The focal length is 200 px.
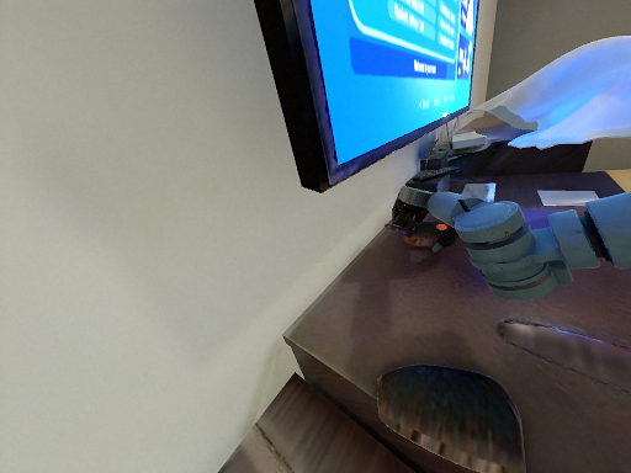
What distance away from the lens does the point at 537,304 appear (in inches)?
12.44

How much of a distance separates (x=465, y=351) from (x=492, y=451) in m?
0.113

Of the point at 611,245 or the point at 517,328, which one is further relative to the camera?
the point at 517,328

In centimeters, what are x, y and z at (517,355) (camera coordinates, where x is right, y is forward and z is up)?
(26.2, 26.3, -15.5)

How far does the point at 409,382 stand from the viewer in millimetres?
235

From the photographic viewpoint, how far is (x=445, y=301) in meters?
0.360

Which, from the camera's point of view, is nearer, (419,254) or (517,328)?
(517,328)

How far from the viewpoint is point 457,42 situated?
0.537 m

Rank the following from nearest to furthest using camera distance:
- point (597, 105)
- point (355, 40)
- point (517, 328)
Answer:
point (355, 40) → point (517, 328) → point (597, 105)

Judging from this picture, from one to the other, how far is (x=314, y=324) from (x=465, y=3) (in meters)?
0.899

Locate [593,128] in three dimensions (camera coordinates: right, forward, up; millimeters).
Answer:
(644, 468, 250)

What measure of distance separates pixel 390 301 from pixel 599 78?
837mm

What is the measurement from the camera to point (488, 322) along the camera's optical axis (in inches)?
12.19

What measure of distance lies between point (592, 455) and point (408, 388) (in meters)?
0.153

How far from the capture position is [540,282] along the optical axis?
8.77 inches

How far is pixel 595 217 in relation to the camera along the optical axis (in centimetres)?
17.7

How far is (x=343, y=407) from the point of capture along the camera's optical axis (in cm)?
36.6
